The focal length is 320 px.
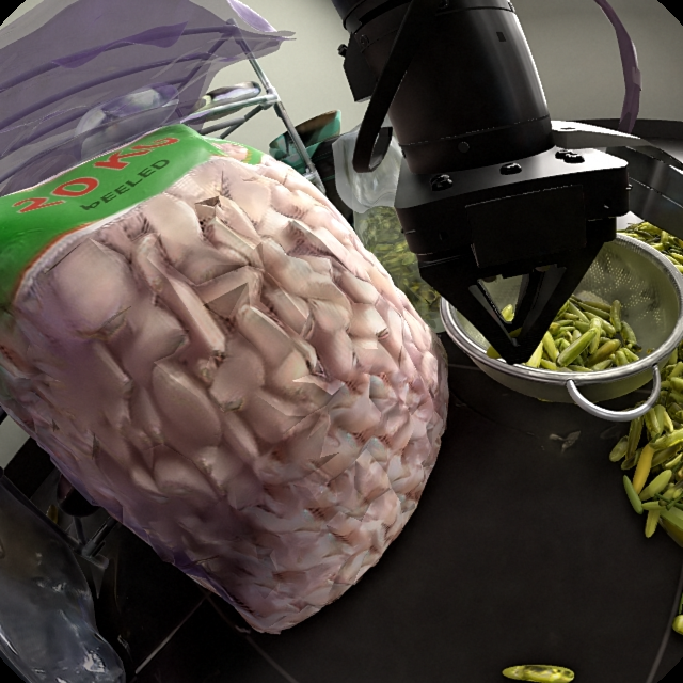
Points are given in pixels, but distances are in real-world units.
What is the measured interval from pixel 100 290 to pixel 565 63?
80.71 inches

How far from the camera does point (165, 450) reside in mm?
130

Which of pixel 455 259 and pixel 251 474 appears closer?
pixel 455 259

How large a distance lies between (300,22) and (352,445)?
161.2 centimetres

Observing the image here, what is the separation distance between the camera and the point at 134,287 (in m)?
0.112

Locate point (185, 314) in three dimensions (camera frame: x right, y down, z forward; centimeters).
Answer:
(-6.6, -1.1, 12.4)

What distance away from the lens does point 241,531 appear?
0.500ft

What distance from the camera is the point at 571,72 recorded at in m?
0.920

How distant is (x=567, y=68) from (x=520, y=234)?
6.484 feet

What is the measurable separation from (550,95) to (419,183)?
6.404ft

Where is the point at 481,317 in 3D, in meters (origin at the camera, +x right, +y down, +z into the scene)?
(0.058, -0.010, 0.123)

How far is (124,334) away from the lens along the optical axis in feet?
0.368

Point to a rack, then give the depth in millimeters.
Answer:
(314, 179), 500 millimeters

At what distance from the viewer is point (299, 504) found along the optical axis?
0.518 ft

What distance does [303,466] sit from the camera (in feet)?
0.514

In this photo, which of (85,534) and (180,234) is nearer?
(180,234)

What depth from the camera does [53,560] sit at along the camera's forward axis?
178mm

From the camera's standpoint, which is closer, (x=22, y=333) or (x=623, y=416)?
(x=22, y=333)
